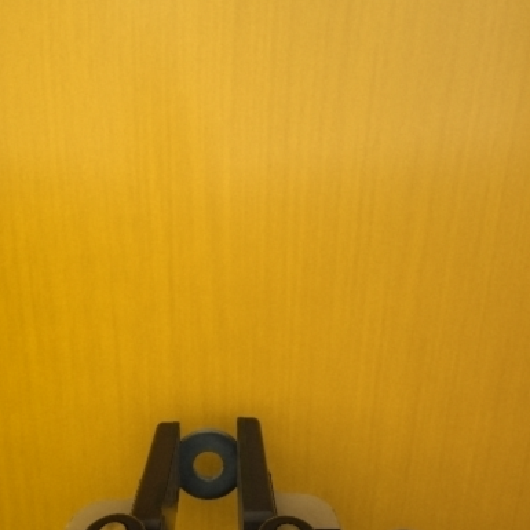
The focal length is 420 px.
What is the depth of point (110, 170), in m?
0.13
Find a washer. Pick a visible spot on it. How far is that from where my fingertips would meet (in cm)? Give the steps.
Where the fingertips would meet: pixel (208, 452), depth ≈ 11.9 cm
Washer: pixel (223, 443), depth ≈ 11.7 cm
Ahead = object depth - fingertip depth = 11.7 - 11.9 = -0.2 cm
Right of the fingertips ≈ 0.4 cm
Down from the fingertips ≈ -0.3 cm
Total distance = √(ahead² + right² + down²) = √((-0.2)² + 0.4² + (-0.3)²) = 0.5 cm
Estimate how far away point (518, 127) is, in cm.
12.8
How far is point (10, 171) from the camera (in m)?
0.13
